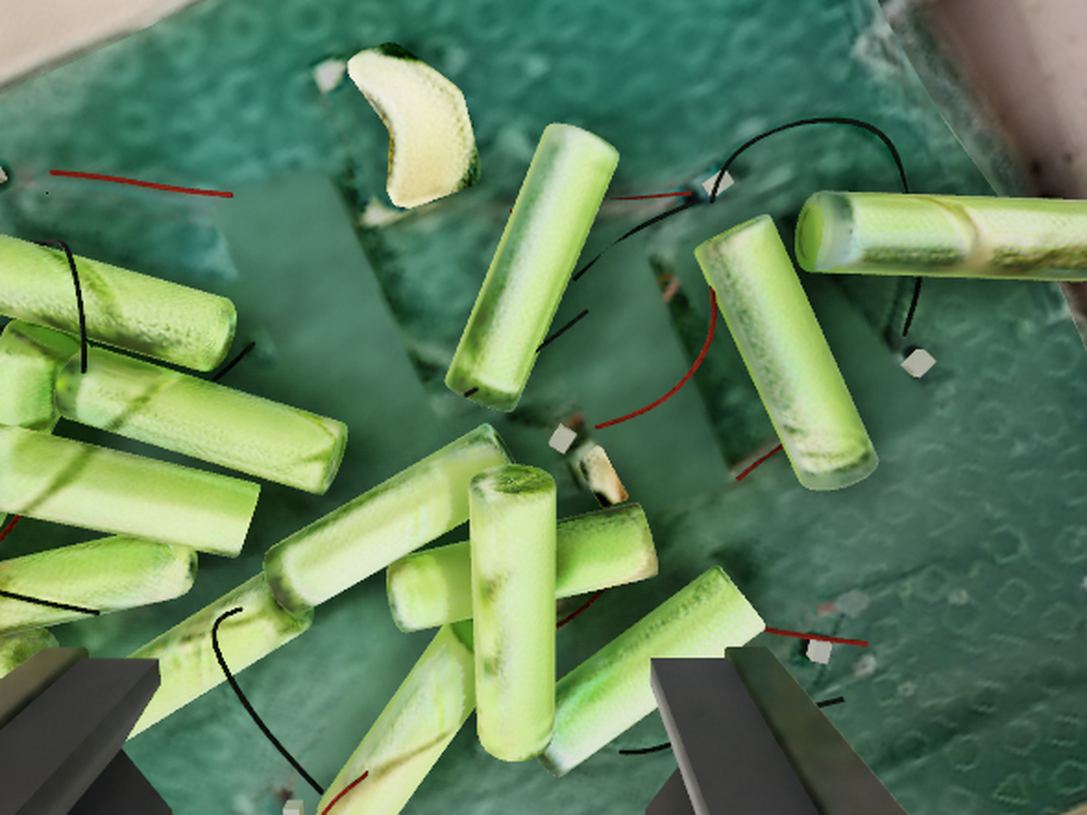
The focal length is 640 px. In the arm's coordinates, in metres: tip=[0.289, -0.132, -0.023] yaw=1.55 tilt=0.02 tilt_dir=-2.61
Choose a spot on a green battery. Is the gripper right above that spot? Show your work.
Green battery: at (512, 607)
Going straight down, the gripper lands at: (460, 523)
Gap right in the image ≈ 0.010 m
Gap up in the image ≈ -0.007 m
Image right, in the arm's axes = (cos(yaw), sin(yaw)) = (cos(1.55), sin(1.55)) = (0.021, 1.000)
Image up, in the arm's axes = (-sin(yaw), cos(yaw)) = (-1.000, 0.021)
Move = gap right × image right + gap up × image up = 0.010 × (0.021, 1.000) + (-0.007) × (-1.000, 0.021) = (0.007, 0.010) m
Goal = tip + move = (0.289, -0.132) + (0.007, 0.010) = (0.296, -0.122) m
Length of the move = √(0.007² + 0.010²) = 0.012 m
Lined up (within 0.02 m)? 0.012 < 0.02, so yes
